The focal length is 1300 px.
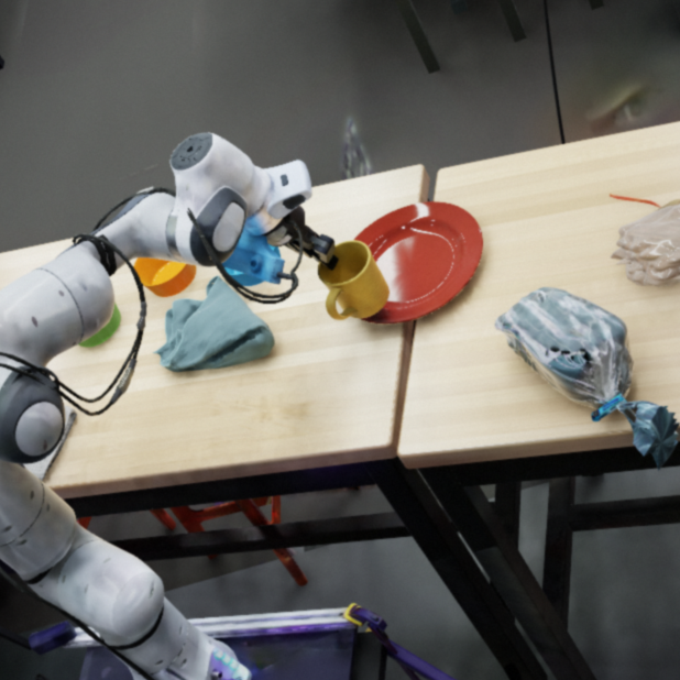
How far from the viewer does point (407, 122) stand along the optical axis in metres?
3.95

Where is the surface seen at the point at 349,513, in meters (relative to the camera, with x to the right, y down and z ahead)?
(0.022, 0.415, 3.114)

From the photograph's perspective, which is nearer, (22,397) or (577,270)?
(22,397)

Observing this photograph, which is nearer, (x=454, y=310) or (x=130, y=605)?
(x=130, y=605)

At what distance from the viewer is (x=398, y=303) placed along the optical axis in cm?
210.9

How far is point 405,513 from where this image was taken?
2111 millimetres

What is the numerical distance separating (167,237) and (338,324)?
429 mm

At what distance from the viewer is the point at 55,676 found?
3.17 m

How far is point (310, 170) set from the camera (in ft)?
13.11

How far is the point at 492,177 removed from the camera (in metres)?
2.22

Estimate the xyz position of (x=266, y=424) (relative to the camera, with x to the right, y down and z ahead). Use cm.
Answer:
(-11.6, 13.4, 207.2)

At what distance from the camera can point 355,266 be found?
2076mm

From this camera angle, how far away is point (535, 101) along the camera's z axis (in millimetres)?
3769

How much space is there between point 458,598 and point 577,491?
667mm

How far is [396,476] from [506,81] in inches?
83.98

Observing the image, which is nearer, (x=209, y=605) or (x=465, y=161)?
(x=209, y=605)

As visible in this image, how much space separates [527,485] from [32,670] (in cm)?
130.5
